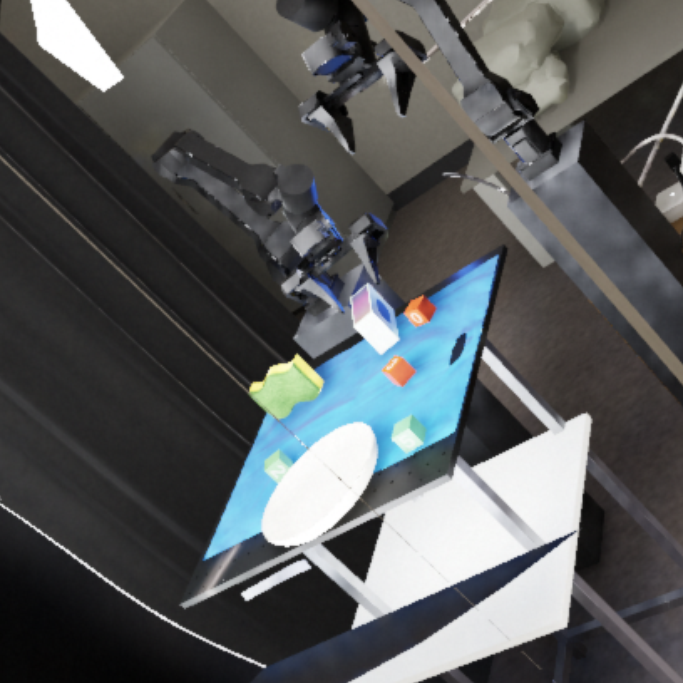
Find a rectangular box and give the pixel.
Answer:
[367, 302]

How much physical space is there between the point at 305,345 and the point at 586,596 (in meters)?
0.731

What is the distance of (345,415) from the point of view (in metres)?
1.733

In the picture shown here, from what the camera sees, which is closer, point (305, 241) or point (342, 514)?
point (342, 514)

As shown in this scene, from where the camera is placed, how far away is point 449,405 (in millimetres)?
1516

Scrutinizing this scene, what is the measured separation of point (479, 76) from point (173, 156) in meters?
0.553

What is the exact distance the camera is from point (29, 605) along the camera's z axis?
1.451 m

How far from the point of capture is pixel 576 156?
1822mm

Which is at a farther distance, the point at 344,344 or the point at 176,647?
the point at 344,344

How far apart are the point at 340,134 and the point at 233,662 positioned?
0.773 m

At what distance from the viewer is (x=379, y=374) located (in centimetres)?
175.2

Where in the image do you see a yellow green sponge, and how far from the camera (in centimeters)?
(290,377), 184.6 centimeters

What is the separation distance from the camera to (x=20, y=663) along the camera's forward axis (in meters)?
1.356

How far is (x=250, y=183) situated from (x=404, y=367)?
46.6cm

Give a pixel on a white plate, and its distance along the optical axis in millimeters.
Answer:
(288, 513), 1624 millimeters

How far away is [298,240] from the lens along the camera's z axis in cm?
181.9

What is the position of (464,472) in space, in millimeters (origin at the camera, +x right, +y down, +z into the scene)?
(166, 177, 1594)

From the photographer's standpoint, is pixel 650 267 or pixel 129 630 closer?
pixel 129 630

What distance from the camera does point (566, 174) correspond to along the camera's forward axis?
1824 mm

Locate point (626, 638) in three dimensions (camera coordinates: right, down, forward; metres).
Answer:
(0.414, 0.431, 1.719)
